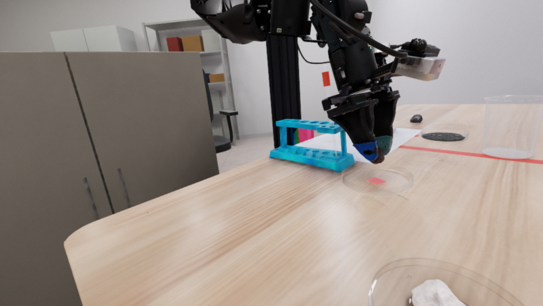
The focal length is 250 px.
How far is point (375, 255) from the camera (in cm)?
22.2
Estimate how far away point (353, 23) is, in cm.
32.7
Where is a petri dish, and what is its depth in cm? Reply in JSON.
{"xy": [439, 131], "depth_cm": 59.4}
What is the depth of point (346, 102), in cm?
31.8
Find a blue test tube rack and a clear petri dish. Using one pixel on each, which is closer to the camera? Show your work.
Blue test tube rack: at (294, 154), depth: about 47.7 cm
Clear petri dish: at (379, 178), depth: about 37.2 cm
Comparison: 37.2 < 47.7
Closer to the camera: clear petri dish
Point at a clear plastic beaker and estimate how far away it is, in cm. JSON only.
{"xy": [518, 123], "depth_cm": 38.2}
